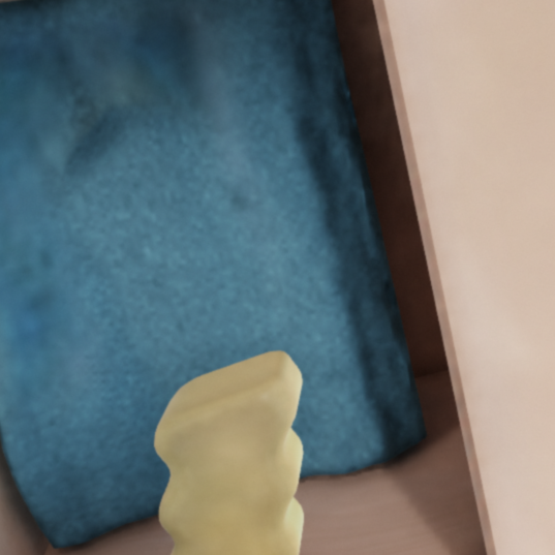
Prompt: So how far away from us is the blue cloth near <181, 246> in this picture? No need to be exact.
Response: 7 inches.

Prompt: So how far away from us is pixel <549, 237> in this picture? No need to be exact.
Response: 4 inches.

Prompt: So how far away from us is pixel <349, 118> in this picture? No need to be exact.
Response: 7 inches.

Prompt: So how far away from us is pixel <486, 543> in this picture? No need to be exact.
Response: 5 inches.

